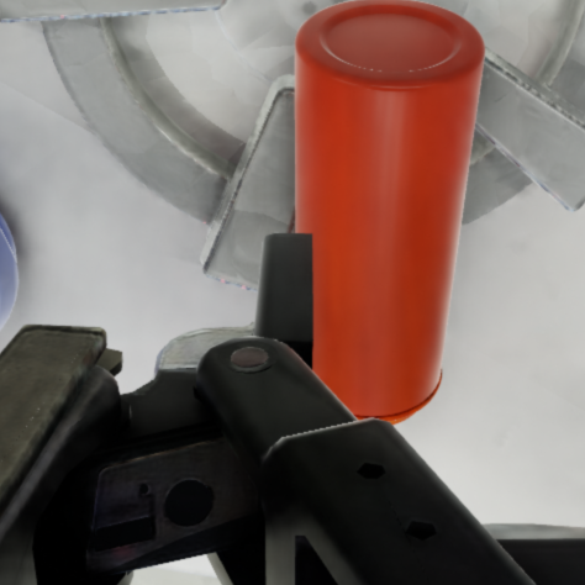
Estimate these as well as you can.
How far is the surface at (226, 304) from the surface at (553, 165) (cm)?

Looks like 9.0 centimetres.

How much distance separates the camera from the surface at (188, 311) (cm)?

The surface at (188, 311) sits about 27.8 centimetres away.

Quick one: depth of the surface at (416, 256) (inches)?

Estimated at 8.5 inches.

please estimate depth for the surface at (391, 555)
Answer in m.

About 0.084 metres.

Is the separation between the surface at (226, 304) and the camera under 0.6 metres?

yes

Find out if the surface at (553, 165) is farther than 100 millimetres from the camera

yes

